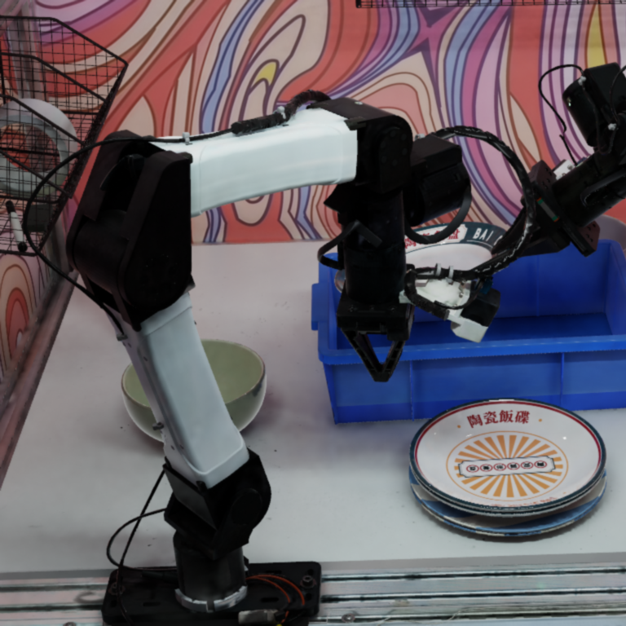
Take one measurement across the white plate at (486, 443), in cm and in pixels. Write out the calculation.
Real span ≈ 20.0 cm
Edge pixels: (409, 454), (606, 454)
Span in pixels = 606 − 409 = 197 px
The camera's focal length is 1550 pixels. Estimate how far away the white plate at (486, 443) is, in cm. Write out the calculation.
Distance = focal length × real span / span in pixels = 1550 × 20.0 / 197 = 157.4 cm
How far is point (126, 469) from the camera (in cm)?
163.6
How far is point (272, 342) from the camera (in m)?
1.861
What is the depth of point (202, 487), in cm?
134.4
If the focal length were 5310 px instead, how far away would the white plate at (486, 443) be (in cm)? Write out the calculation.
Distance = focal length × real span / span in pixels = 5310 × 20.0 / 197 = 539.1 cm
